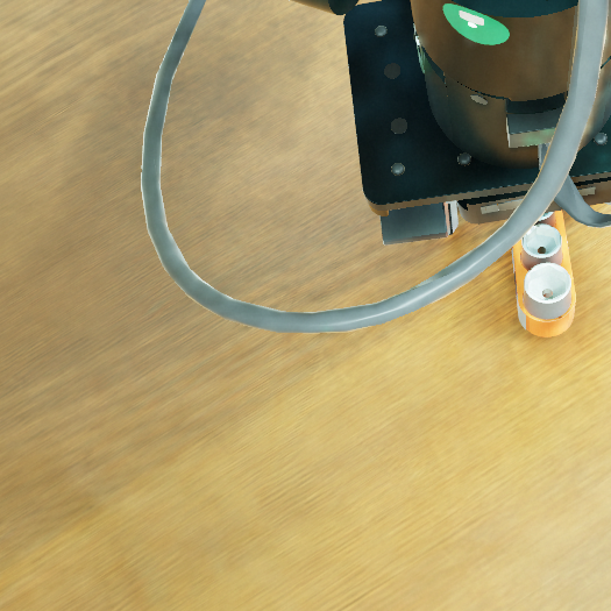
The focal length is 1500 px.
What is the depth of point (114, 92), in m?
0.599
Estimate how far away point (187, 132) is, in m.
0.584
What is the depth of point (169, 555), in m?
0.504
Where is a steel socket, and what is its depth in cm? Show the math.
Position in the image: (556, 292)
Edge pixels: (547, 263), (547, 318)
Size in the image = 318 - 263 = 55 px
Physical size: about 1.9 cm
Distance = focal length * physical size / size in the image = 1500 * 1.9 / 55 = 51.8 cm
